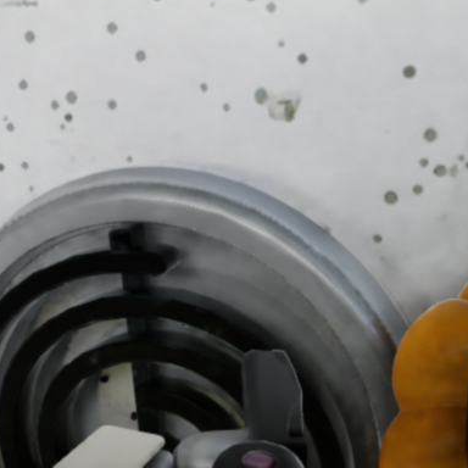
* **finger-to-pixel (141, 341) gap (millimetres):** 65
* **lateral correction for pixel (416, 313):** right
* **pixel (416, 313) range from camera (millimetres):** 205
